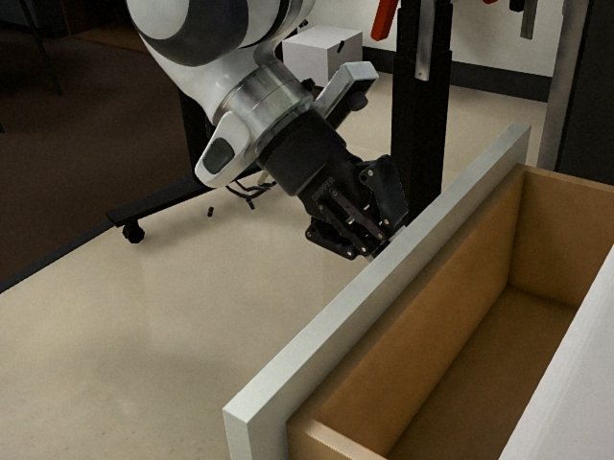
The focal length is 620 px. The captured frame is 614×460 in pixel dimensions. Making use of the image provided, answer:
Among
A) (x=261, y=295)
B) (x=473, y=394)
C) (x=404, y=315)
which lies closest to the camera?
(x=404, y=315)

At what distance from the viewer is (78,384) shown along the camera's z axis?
1257mm

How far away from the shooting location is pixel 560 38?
1349 mm

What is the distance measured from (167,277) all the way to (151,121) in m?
0.999

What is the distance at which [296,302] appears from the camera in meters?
1.436

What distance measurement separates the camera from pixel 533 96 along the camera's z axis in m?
2.332

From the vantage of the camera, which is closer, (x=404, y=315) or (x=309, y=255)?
(x=404, y=315)

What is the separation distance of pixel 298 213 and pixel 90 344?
67.4 centimetres

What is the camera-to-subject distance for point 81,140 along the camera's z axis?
2.237 m

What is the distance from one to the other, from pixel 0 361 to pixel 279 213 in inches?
31.35

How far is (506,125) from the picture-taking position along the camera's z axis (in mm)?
2173

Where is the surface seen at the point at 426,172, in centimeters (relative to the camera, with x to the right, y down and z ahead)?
(20.0, -9.5, 103.7)

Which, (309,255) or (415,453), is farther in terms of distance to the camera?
(309,255)

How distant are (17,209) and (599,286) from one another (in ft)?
6.438

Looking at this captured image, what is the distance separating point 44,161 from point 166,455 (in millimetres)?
1351

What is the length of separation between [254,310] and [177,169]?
2.515 ft

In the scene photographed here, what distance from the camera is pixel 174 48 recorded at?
1.502 feet

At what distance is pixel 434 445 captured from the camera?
20.89 inches

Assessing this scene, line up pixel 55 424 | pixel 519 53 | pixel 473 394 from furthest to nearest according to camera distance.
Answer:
1. pixel 519 53
2. pixel 55 424
3. pixel 473 394

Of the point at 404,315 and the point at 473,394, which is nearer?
the point at 404,315

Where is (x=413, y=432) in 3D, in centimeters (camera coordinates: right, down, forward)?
(9.3, 17.7, 54.2)

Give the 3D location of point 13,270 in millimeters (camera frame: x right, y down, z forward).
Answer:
(-752, 105, 1591)

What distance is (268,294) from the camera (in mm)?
1464
